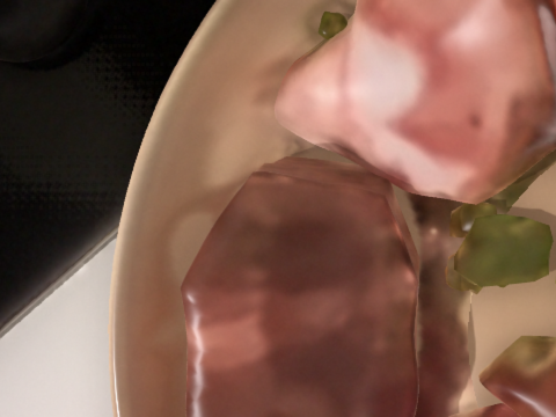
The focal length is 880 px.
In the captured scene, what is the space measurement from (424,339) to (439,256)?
0.020 meters

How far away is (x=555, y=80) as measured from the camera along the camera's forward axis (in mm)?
169

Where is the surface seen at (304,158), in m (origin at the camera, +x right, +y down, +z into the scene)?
(0.006, -0.012, 0.207)

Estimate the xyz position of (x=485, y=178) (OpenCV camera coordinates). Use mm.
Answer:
(44, -6, 185)

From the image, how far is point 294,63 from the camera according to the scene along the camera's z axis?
20.1 centimetres

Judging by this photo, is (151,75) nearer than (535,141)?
No

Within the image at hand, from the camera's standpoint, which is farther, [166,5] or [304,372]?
[166,5]

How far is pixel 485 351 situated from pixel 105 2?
0.425 feet

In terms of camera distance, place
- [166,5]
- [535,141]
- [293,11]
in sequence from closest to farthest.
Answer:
[535,141] < [293,11] < [166,5]

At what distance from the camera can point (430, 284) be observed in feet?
0.679

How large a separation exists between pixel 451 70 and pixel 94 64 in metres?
0.099

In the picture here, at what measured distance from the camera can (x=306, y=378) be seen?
186 mm

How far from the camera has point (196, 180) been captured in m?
0.198

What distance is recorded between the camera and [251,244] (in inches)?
7.15

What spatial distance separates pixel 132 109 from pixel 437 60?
8.6 centimetres

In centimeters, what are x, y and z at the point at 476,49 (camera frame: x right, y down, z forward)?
(3.9, -3.1, 17.2)

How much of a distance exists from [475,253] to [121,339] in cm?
8.1

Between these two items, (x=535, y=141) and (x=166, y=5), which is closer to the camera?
(x=535, y=141)

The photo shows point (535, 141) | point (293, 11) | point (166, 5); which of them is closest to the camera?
point (535, 141)

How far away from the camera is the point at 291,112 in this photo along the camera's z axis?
200 millimetres

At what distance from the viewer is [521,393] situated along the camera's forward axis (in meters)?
0.195

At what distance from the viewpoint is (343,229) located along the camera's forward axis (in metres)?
0.185

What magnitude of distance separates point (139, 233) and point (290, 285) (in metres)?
0.035
